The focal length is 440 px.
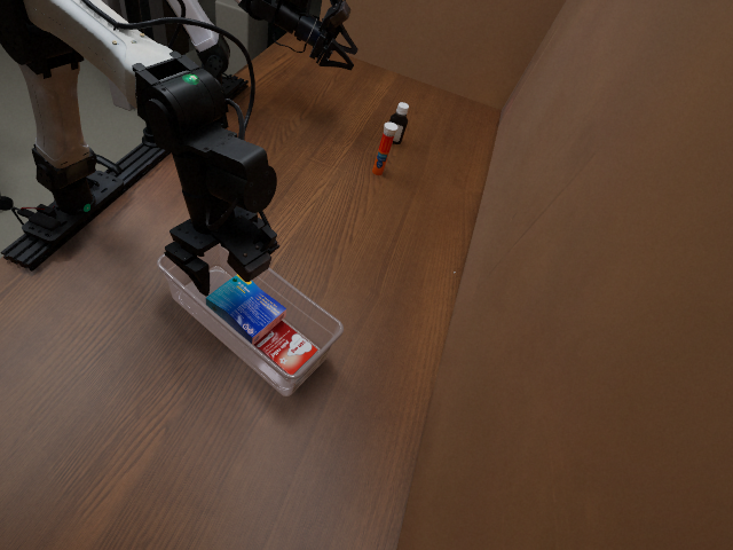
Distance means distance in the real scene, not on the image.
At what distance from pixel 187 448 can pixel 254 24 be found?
2.203 meters

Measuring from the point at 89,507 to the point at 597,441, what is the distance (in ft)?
2.003

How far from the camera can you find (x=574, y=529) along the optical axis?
315 mm

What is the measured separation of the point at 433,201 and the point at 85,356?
0.828 meters

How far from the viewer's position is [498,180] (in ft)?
3.510

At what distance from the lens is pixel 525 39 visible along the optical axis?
1351mm

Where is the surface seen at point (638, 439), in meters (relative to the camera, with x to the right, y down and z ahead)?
(0.176, 0.107, 0.297)

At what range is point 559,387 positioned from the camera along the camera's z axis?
1.345 ft

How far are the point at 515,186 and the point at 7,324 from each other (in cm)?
94.1

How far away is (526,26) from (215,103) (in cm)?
119.8

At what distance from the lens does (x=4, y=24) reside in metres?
0.489

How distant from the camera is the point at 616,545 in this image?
27.7cm

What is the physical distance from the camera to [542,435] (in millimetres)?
402

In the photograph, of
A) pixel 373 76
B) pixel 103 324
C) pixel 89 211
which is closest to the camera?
pixel 103 324

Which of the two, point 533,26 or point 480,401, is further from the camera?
point 533,26

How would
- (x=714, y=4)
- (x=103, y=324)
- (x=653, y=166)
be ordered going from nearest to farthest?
(x=653, y=166) < (x=714, y=4) < (x=103, y=324)

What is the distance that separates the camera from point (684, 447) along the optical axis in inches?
10.35

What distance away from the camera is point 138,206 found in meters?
0.895

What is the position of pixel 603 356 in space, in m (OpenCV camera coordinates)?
(0.191, 0.067, 0.370)

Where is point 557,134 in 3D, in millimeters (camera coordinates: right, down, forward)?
(325, -241, 776)

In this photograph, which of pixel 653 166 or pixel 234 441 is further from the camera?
pixel 234 441

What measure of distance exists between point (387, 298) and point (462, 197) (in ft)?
1.366
